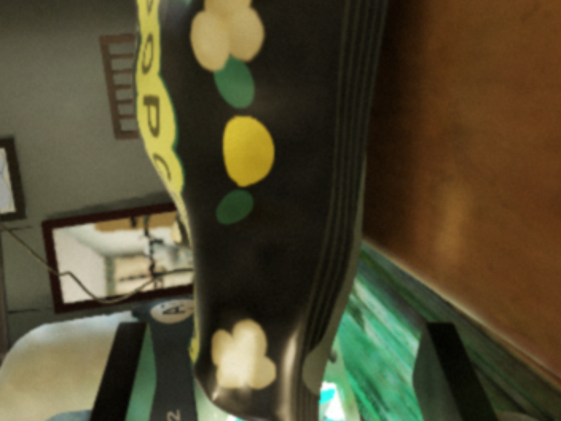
Q1. Depth of the surface at (184, 37) from the viewer?
A. 4.6 inches
B. 2.8 inches
A1. A. 4.6 inches

Q2. How much space is there between your fingertips and the surface at (185, 101)?
A. 5.4 inches
B. 23.8 inches
C. 2.6 inches
D. 11.3 inches
A2. C. 2.6 inches

Q3. What left-right shift would put the TCP in line with the surface at (184, 37)?
A. 0.9 inches right
B. 0.9 inches left
A3. B. 0.9 inches left

